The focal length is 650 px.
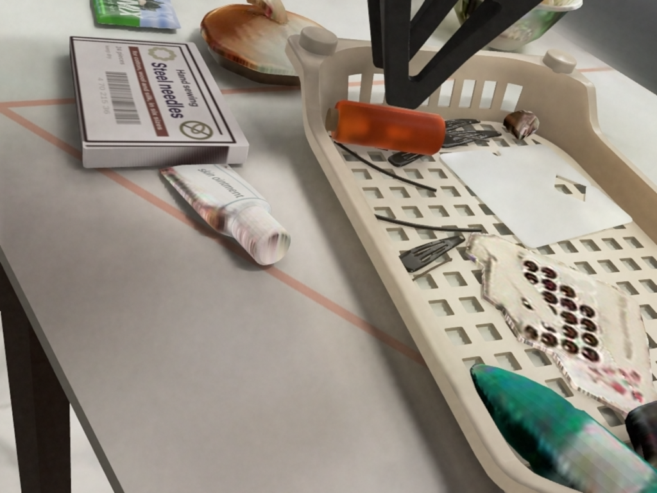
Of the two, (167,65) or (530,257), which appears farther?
(167,65)

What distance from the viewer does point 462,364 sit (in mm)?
232

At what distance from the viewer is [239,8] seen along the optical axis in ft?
1.23

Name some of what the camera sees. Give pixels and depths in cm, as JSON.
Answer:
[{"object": "white card", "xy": [512, 199], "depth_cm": 32.0}, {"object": "small brown hair clip", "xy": [523, 125], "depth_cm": 36.2}, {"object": "small white ointment tube", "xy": [210, 199], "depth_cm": 25.2}, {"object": "orange thread spool", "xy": [401, 131], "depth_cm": 31.1}, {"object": "white printed box", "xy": [133, 121], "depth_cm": 27.8}]

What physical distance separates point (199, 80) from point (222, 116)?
0.03 meters

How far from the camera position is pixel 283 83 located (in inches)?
13.98

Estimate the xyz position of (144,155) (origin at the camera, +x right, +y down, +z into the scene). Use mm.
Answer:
(-75, -37, 267)

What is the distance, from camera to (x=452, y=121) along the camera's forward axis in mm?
364

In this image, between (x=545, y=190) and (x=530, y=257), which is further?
(x=545, y=190)

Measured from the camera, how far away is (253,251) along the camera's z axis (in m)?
0.24

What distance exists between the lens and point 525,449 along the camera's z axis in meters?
0.20

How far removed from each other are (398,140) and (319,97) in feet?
0.14

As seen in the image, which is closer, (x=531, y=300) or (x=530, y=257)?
(x=531, y=300)

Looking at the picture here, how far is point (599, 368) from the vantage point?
0.804 feet

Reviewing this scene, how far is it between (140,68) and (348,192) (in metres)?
0.13

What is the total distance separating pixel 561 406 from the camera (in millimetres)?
198

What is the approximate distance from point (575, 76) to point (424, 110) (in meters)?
0.09

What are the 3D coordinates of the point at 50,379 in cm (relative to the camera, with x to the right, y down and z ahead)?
(-24.0, 11.5, 56.4)
